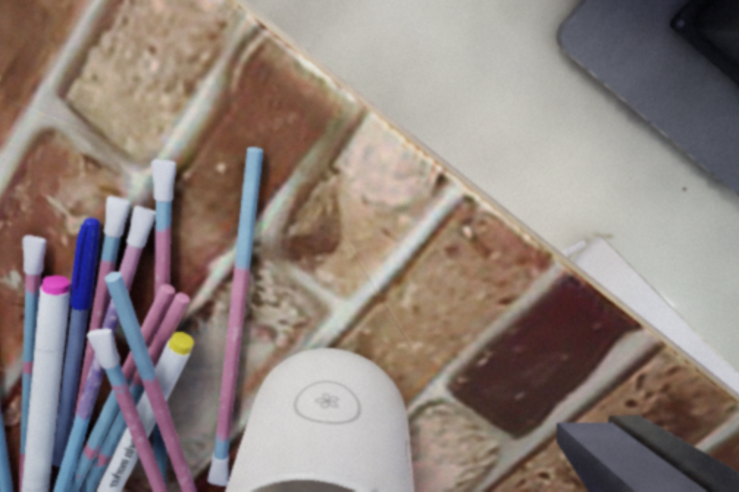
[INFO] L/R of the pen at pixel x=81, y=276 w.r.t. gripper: left
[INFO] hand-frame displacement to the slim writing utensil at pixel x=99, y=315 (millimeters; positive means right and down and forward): [-91, 19, 198]
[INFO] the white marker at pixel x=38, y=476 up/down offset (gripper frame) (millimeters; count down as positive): 110
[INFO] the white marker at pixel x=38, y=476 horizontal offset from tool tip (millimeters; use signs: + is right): -132
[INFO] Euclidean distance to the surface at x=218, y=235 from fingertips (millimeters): 190
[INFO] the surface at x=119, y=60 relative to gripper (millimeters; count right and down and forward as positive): [-72, -99, 168]
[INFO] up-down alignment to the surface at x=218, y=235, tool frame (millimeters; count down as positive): -21
